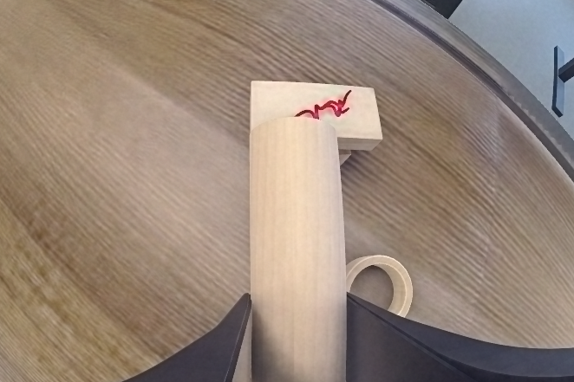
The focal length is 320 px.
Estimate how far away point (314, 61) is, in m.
0.198
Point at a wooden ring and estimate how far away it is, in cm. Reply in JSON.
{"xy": [406, 295], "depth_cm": 15.2}
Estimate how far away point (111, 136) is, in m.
0.179
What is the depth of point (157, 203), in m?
0.171
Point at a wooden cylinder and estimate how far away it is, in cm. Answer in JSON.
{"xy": [285, 346], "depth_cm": 7.9}
